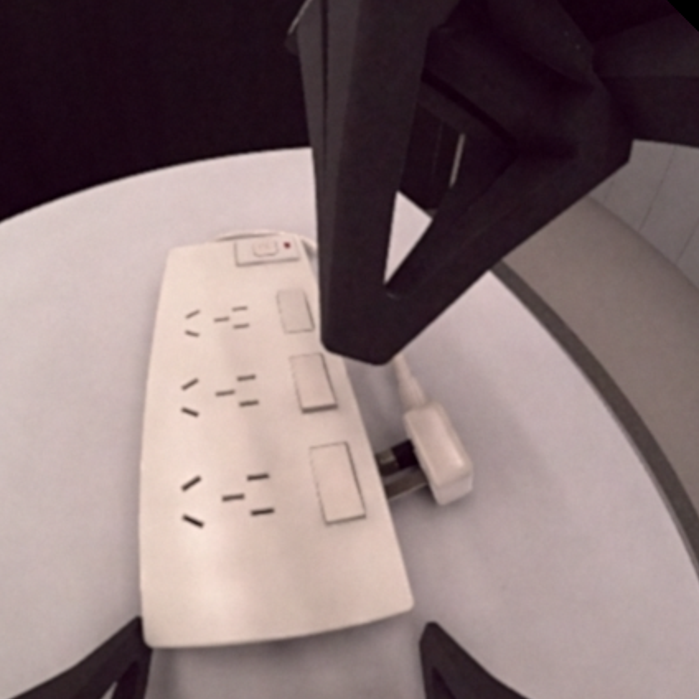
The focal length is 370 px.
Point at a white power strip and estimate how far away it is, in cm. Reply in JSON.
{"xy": [238, 323], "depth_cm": 16.9}
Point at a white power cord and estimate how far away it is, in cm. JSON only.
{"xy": [436, 439], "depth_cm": 12.3}
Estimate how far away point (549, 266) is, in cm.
141.0
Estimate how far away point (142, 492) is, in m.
0.12
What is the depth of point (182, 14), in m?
0.67
